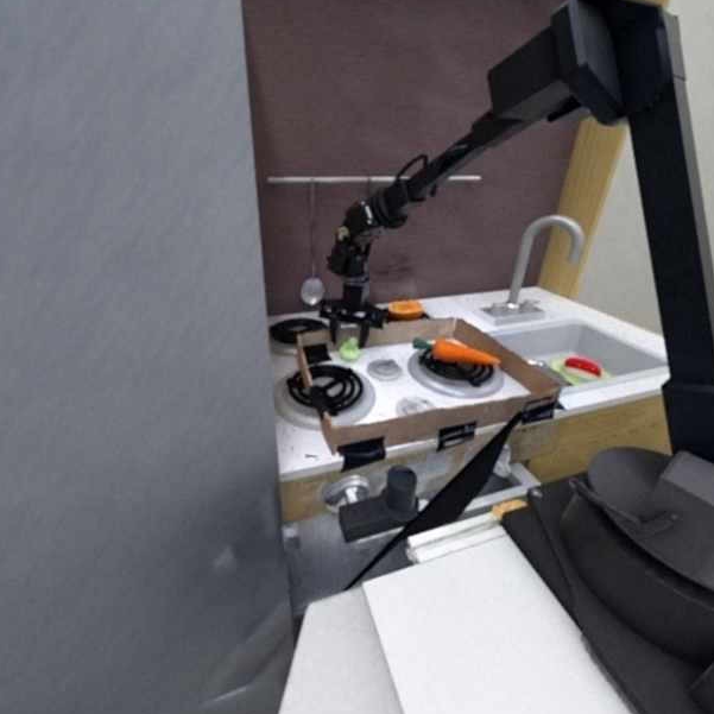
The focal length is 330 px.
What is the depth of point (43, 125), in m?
0.171
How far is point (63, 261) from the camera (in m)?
0.197
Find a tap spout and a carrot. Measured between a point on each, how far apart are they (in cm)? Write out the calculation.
Tap spout: pixel (577, 250), depth ≈ 56.0 cm
Carrot: pixel (454, 352), depth ≈ 48.6 cm
Difference in the image plane ≈ 28.5 cm
Depth difference = 56.0 - 48.6 = 7.4 cm
Total distance = √(difference in the image plane² + depth difference²) = √(28.5² + 7.4²) = 29.4 cm
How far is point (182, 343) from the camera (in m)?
0.237
